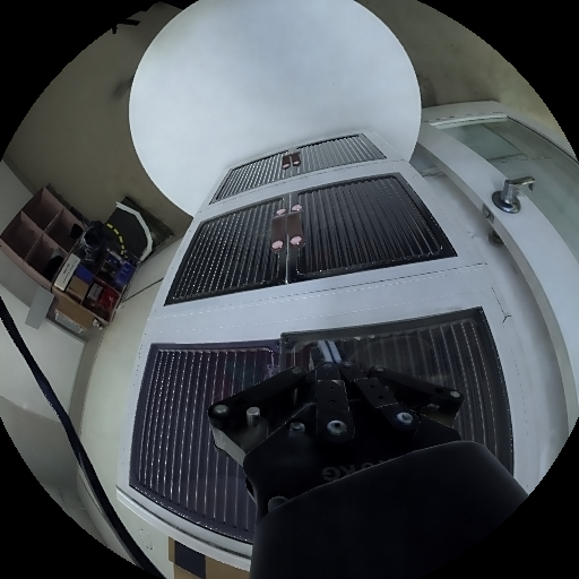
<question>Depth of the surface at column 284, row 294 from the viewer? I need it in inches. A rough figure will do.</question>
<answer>9 inches</answer>
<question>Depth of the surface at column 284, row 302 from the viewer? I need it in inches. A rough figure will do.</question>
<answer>9 inches</answer>
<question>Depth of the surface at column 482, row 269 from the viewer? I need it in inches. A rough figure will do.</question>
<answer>6 inches</answer>
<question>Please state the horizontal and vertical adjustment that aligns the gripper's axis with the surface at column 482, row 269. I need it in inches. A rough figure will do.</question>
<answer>Right by 7 inches, up by 3 inches</answer>
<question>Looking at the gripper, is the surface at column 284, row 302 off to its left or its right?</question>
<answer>Left</answer>
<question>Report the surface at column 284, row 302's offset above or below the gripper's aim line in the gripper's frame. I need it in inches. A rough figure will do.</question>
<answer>Up by 1 inch</answer>
